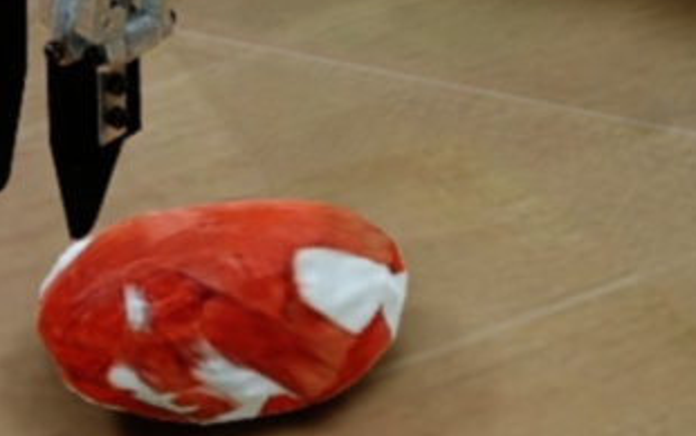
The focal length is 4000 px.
### What's farther from the viewpoint: the spot at (423, 16) or the spot at (124, 73)?
A. the spot at (423, 16) B. the spot at (124, 73)
A

### Is the gap between the camera and the spot at (288, 243) smaller than 2.5 m?
A. Yes B. No
A

### Please tell me the depth of the spot at (108, 369) as seen from the camera.
A. 2.032 m B. 1.064 m
B

